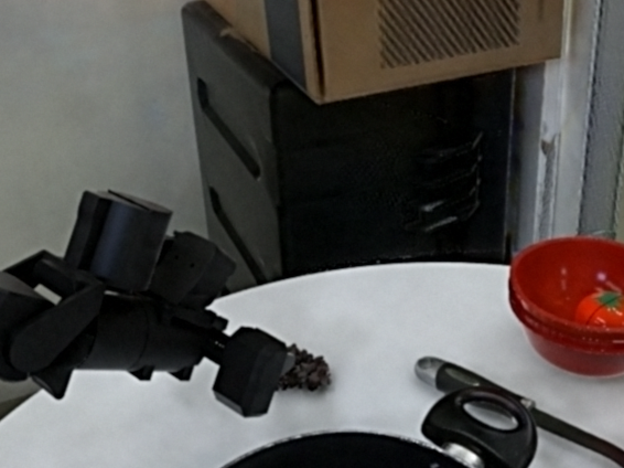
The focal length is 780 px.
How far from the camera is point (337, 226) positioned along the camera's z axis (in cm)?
107.8

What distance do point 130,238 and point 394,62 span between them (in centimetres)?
45.8

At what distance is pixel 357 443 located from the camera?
57.0cm

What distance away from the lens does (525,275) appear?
0.794 metres

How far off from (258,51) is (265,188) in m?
0.191

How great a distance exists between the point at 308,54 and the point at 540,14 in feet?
0.980

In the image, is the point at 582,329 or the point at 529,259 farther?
the point at 529,259

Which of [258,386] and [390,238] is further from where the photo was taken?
[390,238]

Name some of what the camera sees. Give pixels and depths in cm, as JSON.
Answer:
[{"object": "red bowl", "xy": [568, 270], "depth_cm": 82.0}]

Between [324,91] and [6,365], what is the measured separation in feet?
1.636

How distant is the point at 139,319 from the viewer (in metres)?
0.586

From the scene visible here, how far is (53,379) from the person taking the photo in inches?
21.80

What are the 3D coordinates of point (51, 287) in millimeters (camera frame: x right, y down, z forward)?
(-180, 37, 549)

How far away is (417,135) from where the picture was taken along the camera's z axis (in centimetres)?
106.4

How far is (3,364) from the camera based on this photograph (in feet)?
1.650

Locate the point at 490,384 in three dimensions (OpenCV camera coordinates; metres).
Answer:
(0.162, 0.137, 0.710)

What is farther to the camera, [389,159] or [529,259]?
[389,159]

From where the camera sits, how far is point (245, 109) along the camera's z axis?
1093 mm
